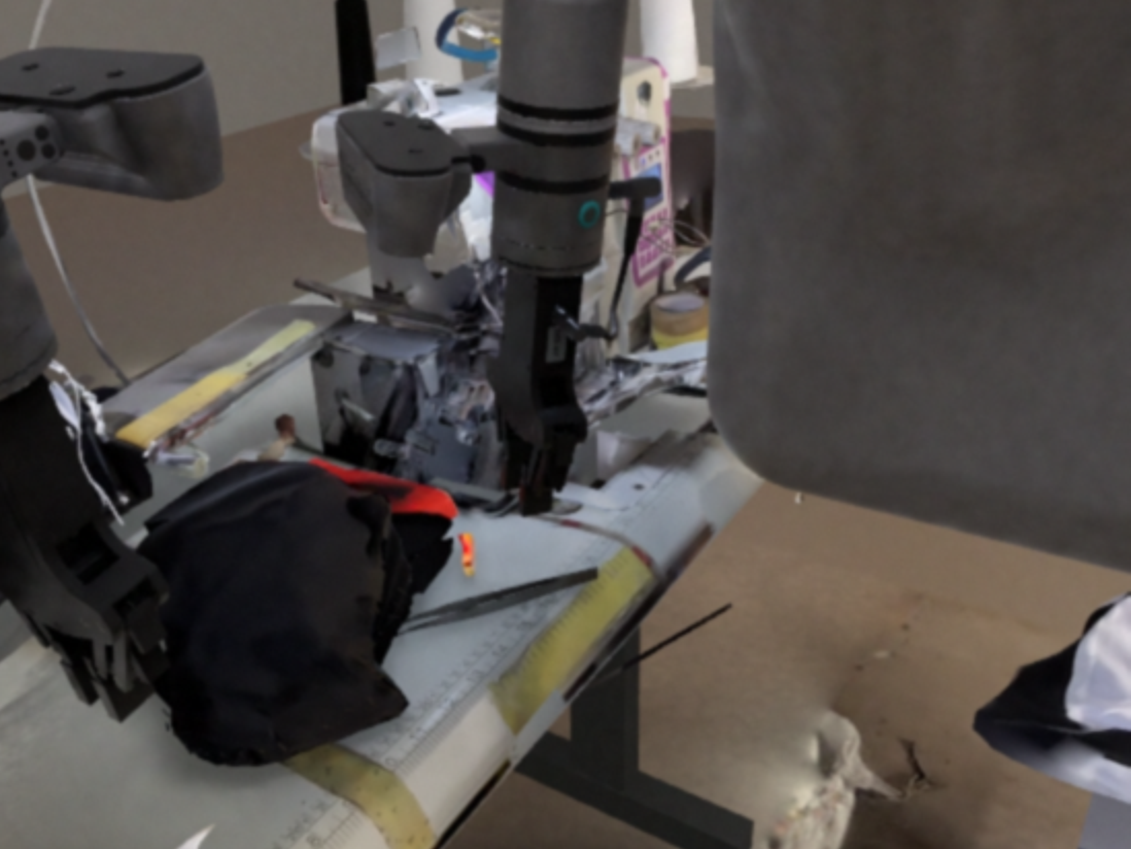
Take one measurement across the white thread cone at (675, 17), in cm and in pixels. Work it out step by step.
Actual size ≈ 5.3 cm
Edge pixels: (640, 21), (694, 16)
Size in the image = √((694 - 640)² + (21 - 16)²) = 54 px
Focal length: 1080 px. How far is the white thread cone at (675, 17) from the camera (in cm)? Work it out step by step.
Depth = focal length · actual size / size in the image = 1080 · 5.3 / 54 = 106.0 cm
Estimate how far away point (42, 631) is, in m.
0.404
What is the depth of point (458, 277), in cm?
76.2
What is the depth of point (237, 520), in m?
0.547
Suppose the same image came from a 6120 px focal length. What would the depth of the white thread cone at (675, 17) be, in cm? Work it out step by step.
Depth = focal length · actual size / size in the image = 6120 · 5.3 / 54 = 600.7 cm
